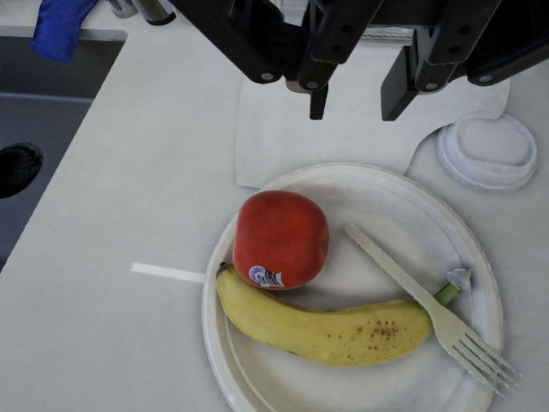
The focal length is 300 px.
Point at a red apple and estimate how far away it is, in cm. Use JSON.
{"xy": [281, 221], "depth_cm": 20.2}
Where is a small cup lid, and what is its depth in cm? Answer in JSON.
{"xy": [482, 144], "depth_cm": 28.3}
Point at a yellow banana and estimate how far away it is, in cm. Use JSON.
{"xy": [316, 342], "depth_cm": 20.4}
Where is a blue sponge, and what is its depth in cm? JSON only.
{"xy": [58, 40], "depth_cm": 39.8}
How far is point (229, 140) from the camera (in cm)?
32.3
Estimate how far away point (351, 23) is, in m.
0.081
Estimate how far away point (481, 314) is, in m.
0.217
